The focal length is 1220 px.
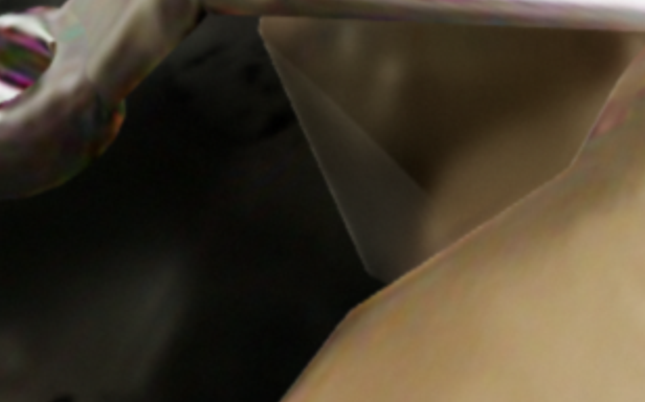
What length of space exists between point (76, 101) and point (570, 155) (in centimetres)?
6.5

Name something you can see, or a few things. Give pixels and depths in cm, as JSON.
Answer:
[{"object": "long silver wrench", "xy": [59, 99], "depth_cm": 12.3}]

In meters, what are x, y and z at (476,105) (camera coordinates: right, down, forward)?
(0.020, -0.012, 0.156)

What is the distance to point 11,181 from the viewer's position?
126 mm

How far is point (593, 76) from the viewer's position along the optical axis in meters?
0.152

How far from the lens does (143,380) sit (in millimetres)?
202

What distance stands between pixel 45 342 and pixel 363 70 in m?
0.088

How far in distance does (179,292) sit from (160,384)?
1.9 centimetres

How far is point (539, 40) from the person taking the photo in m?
0.154

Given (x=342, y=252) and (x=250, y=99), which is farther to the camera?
(x=250, y=99)

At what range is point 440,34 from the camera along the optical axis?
0.519ft

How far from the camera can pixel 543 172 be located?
0.156m

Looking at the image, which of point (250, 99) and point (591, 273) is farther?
point (250, 99)

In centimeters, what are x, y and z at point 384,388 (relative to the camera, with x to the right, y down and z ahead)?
(0.6, 2.0, 12.7)

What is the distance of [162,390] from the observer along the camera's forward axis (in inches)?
7.84

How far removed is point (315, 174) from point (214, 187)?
2.0cm

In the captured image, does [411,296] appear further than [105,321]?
No

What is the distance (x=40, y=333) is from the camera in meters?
0.217
